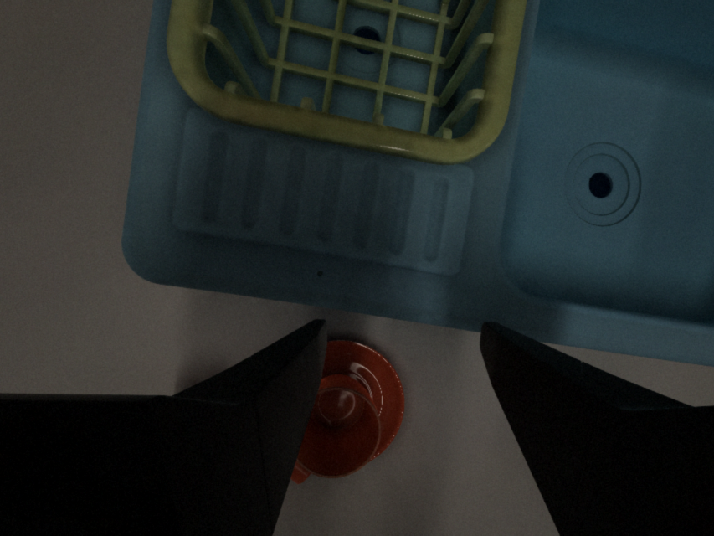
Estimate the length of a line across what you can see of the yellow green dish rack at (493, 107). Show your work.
Real size ≈ 13.7 cm
Edge pixels: (179, 82), (513, 82)
Size in pixels = 513 − 179 = 334 px
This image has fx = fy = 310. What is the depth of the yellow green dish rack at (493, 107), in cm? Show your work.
Distance = focal length × real size ÷ size in pixels = 310 × 13.7 ÷ 334 = 12.7 cm
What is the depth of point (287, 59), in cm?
18.5
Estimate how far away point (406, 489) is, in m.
0.246
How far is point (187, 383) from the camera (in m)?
0.227
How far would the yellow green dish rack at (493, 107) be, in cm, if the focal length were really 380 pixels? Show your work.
Distance = focal length × real size ÷ size in pixels = 380 × 13.7 ÷ 334 = 15.6 cm
